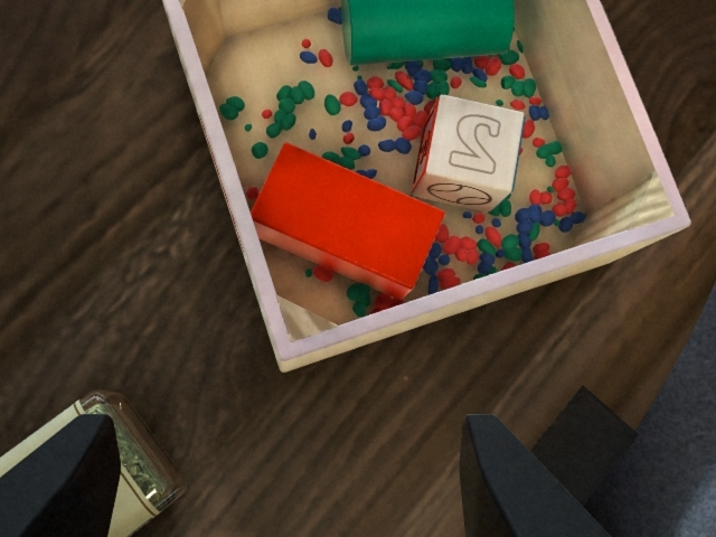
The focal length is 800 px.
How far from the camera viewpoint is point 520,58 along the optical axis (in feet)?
1.020

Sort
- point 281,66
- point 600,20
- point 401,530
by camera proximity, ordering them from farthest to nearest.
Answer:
point 281,66, point 401,530, point 600,20

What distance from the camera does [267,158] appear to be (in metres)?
0.295

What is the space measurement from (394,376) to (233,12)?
0.144 m

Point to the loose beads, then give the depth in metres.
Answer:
(421, 78), 0.303 metres

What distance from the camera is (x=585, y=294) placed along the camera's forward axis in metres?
0.303

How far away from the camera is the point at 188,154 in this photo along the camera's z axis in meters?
0.299

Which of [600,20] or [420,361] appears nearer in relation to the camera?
[600,20]

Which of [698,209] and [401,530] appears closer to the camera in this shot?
[401,530]

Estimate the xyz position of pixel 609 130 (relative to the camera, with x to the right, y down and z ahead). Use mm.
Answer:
(84, -46, 267)

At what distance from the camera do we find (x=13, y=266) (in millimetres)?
286

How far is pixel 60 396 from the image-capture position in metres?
0.279

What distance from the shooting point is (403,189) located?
0.298 meters

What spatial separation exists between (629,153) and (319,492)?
0.512 feet

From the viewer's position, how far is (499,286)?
237mm

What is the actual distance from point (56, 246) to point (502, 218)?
164mm

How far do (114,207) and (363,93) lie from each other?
0.102 m

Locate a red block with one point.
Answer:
[308, 195]

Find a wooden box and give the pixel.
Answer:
(555, 55)

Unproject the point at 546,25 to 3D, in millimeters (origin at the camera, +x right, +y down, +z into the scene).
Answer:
(68, -87, 286)
